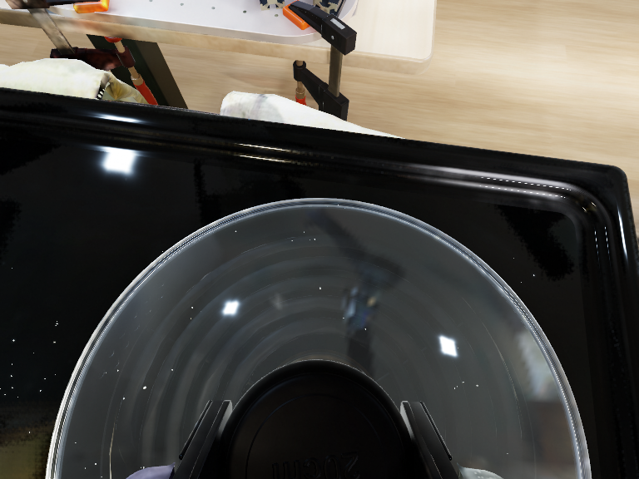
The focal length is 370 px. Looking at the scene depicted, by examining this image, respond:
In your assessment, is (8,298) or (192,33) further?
(192,33)

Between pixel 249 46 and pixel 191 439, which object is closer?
pixel 191 439

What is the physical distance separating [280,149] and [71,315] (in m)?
0.155

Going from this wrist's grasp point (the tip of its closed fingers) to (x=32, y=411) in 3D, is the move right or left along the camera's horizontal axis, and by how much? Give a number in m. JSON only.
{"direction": "left", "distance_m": 0.146}

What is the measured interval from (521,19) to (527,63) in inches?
9.45

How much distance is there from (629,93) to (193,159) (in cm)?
179.6

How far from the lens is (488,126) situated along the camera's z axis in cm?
135.3

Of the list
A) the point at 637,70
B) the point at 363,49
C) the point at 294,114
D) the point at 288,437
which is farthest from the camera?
the point at 637,70

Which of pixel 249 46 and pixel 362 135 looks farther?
pixel 249 46

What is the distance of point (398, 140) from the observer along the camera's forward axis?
24.1cm

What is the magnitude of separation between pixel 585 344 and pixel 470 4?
1.798 metres

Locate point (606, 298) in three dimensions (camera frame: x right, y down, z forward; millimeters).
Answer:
(163, 33, 210)

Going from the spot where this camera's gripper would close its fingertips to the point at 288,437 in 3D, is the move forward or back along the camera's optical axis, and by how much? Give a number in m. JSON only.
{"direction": "back", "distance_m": 0.025}

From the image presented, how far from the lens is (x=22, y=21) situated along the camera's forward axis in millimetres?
484

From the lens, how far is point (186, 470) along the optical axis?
0.085 meters

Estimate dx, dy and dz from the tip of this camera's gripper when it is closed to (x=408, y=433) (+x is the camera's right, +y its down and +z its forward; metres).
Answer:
(0.025, -0.008, -0.020)

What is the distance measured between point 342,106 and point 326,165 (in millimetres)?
289

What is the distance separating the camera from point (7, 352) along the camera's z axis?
200mm

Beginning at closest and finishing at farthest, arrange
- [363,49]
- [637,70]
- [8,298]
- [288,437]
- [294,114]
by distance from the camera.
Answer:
[288,437] → [8,298] → [294,114] → [363,49] → [637,70]

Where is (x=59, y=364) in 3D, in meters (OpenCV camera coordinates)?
(-0.139, 0.067, 0.198)

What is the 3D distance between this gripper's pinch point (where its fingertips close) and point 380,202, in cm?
14.6

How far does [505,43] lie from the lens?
149.5cm

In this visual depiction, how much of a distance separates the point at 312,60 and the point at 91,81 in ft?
0.843

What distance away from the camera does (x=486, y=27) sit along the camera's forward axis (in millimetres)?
1527

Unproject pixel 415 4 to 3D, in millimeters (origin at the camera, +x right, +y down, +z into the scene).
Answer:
(126, -309, 486)

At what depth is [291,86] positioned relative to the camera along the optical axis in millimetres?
1409

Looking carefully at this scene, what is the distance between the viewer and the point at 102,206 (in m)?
0.231
